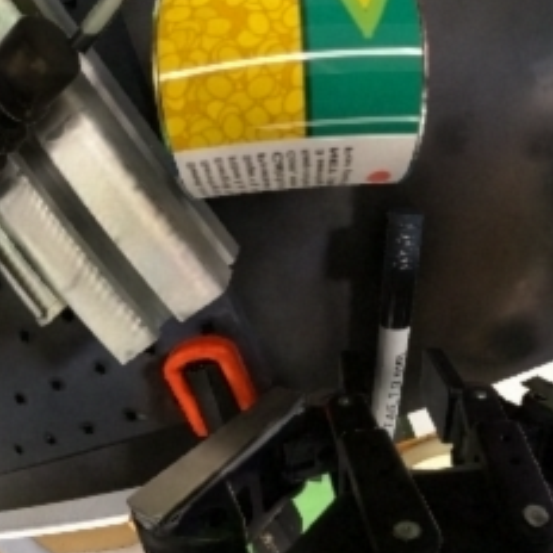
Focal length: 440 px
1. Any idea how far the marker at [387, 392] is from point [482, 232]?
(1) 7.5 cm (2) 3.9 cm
(1) 7.5 cm
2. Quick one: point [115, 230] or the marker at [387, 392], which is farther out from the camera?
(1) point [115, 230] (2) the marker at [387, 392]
(2) the marker at [387, 392]
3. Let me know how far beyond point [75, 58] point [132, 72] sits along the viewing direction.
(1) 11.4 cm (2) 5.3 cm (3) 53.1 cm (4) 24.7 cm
(2) 5.3 cm
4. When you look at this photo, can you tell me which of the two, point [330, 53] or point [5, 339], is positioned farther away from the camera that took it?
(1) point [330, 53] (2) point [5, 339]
(2) point [5, 339]
